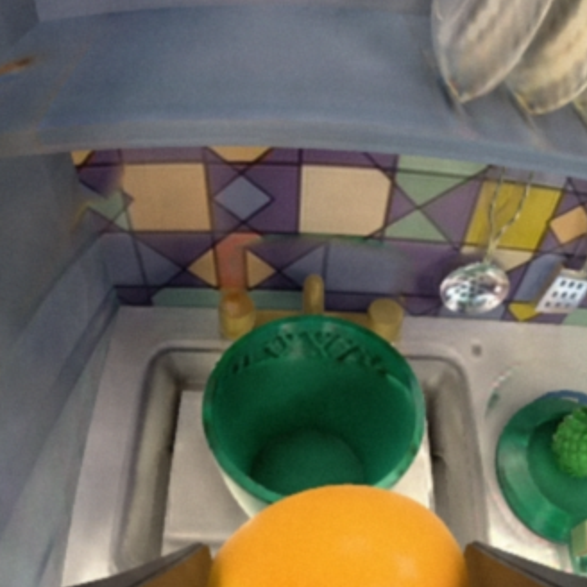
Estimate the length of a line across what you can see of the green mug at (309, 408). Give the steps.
Actual span ≈ 9.7 cm
Edges: (204, 429), (420, 387)
Apparent span = √((420 - 204)² + (429 - 387)²) = 220 px
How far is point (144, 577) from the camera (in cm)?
7.5
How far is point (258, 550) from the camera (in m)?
0.10
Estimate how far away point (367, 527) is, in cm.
10.1
